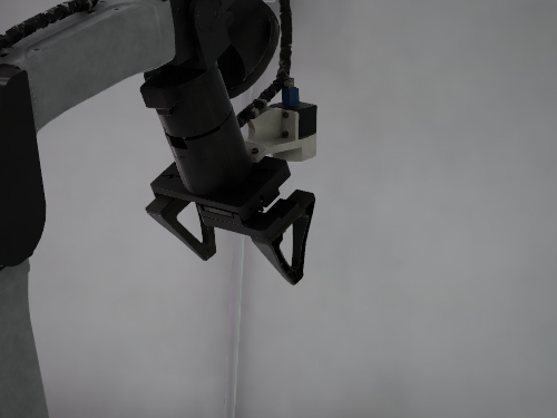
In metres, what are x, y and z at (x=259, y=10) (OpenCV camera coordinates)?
(-0.015, -0.157, 1.389)

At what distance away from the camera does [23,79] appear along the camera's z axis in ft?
3.650

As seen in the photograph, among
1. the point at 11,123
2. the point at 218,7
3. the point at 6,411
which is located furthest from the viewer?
the point at 218,7

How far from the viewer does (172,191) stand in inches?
55.08

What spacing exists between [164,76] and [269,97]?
0.450 feet

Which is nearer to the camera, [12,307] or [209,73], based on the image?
[12,307]

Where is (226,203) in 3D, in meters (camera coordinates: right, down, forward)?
(-0.040, -0.004, 1.364)

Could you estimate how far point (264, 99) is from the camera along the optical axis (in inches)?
56.43

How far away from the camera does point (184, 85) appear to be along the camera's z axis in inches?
52.01

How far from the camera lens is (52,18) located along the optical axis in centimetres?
119.0

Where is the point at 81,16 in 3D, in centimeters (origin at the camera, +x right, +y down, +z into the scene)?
(-13.7, -13.4, 121.9)

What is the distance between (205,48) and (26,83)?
21.5cm

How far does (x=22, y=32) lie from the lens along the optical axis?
116.5 cm

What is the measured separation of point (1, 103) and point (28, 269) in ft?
0.425

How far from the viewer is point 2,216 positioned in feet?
3.657

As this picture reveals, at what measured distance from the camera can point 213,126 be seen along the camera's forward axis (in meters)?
1.347

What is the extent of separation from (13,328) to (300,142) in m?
0.359

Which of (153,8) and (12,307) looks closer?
(12,307)

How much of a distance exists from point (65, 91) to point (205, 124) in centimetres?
18.3

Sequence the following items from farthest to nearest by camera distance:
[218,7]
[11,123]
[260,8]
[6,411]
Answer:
[260,8], [218,7], [6,411], [11,123]

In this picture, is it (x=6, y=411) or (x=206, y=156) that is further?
(x=206, y=156)

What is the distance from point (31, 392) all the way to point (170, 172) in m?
0.279

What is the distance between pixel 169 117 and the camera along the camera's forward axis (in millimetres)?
1342
